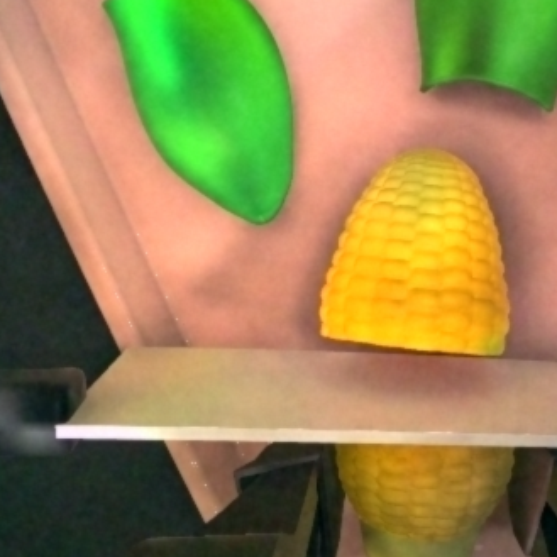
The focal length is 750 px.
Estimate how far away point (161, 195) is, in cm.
17.6
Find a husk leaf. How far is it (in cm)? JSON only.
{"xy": [192, 43], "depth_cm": 15.4}
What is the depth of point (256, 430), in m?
0.116
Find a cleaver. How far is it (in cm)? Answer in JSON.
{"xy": [12, 415], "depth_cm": 11.3}
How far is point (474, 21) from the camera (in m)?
0.142
